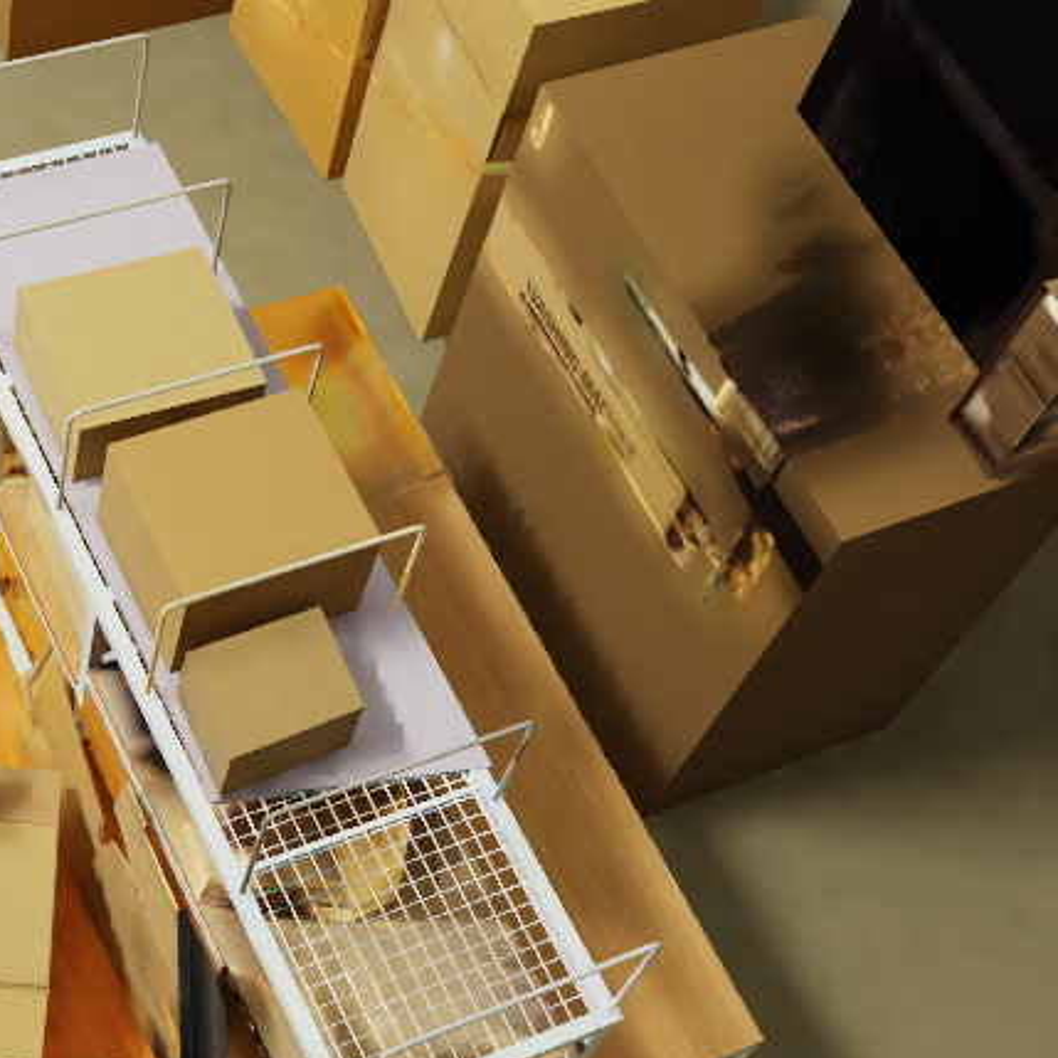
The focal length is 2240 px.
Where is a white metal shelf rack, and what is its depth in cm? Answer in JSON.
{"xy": [405, 1012], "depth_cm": 345.8}
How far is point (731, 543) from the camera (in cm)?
446.5
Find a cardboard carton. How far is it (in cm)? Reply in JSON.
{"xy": [289, 694], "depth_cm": 332.4}
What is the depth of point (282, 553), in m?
3.354
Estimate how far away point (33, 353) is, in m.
3.626
